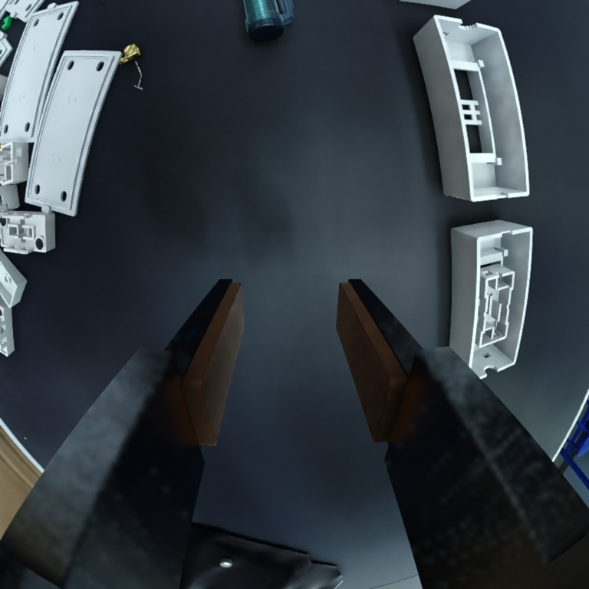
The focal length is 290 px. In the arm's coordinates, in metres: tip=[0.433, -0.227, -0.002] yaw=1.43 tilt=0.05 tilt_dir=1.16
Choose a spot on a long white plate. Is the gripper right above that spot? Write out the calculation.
Long white plate: pixel (69, 93)
Spot straight below the gripper: (284, 267)
Error right in the image: about -0.098 m
Error up in the image: about 0.087 m
Image right, in the arm's axes = (cos(yaw), sin(yaw)) = (cos(1.43), sin(1.43)) = (0.140, 0.990)
Image up, in the arm's axes = (-sin(yaw), cos(yaw)) = (-0.990, 0.140)
Move = error right * image right + error up * image up = -0.098 * (0.140, 0.990) + 0.087 * (-0.990, 0.140) = (-0.100, -0.085) m
New position = tip + move = (0.433, -0.227) + (-0.100, -0.085) = (0.333, -0.312) m
Distance to move = sqrt((-0.100)^2 + (-0.085)^2) = 0.131 m
Lined up (within 0.02 m)? 0.131 >= 0.02, so no
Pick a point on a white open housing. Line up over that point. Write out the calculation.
White open housing: pixel (499, 146)
Spot straight below the gripper: (284, 267)
Error right in the image: about 0.098 m
Error up in the image: about 0.062 m
Image right, in the arm's axes = (cos(yaw), sin(yaw)) = (cos(1.43), sin(1.43)) = (0.140, 0.990)
Image up, in the arm's axes = (-sin(yaw), cos(yaw)) = (-0.990, 0.140)
Move = error right * image right + error up * image up = 0.098 * (0.140, 0.990) + 0.062 * (-0.990, 0.140) = (-0.048, 0.106) m
New position = tip + move = (0.433, -0.227) + (-0.048, 0.106) = (0.385, -0.121) m
Distance to move = sqrt((-0.048)^2 + 0.106^2) = 0.116 m
Lined up to begin with (within 0.02 m)? 0.116 >= 0.02, so no
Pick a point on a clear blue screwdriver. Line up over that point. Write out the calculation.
Clear blue screwdriver: pixel (258, 15)
Spot straight below the gripper: (284, 267)
Error right in the image: about -0.011 m
Error up in the image: about 0.101 m
Image right, in the arm's axes = (cos(yaw), sin(yaw)) = (cos(1.43), sin(1.43)) = (0.140, 0.990)
Image up, in the arm's axes = (-sin(yaw), cos(yaw)) = (-0.990, 0.140)
Move = error right * image right + error up * image up = -0.011 * (0.140, 0.990) + 0.101 * (-0.990, 0.140) = (-0.102, 0.003) m
New position = tip + move = (0.433, -0.227) + (-0.102, 0.003) = (0.331, -0.224) m
Distance to move = sqrt((-0.102)^2 + 0.003^2) = 0.102 m
Lined up to begin with (within 0.02 m)? 0.102 >= 0.02, so no
